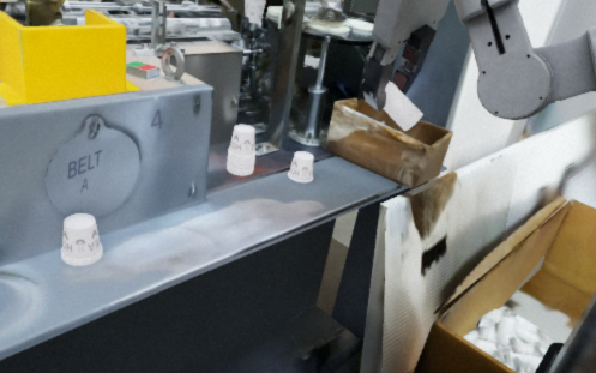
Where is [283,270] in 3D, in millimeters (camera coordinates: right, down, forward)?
(-35, 204, 1195)

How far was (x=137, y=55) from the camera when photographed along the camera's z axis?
774 millimetres

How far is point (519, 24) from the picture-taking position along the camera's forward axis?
595 mm

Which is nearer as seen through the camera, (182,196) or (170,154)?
(170,154)

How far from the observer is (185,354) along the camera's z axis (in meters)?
1.057

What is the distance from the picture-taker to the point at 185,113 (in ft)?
2.244

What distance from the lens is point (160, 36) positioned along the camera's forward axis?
2.589 ft

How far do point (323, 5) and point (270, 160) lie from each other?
0.980 feet

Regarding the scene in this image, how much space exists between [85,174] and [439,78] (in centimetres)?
68.0

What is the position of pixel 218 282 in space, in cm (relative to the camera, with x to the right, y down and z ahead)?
(-16.6, 20.1, 103.0)

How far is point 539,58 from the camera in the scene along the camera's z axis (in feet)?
1.949

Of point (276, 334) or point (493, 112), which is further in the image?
point (276, 334)

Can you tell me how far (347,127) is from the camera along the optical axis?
97.9 centimetres

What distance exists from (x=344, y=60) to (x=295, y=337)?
72.1cm

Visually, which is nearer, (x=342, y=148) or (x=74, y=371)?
(x=74, y=371)

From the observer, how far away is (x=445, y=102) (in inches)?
38.47

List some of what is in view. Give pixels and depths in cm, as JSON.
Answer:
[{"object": "yellow guard box", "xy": [91, 60], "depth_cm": 58.4}]

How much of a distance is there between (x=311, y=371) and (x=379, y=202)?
1.467 ft
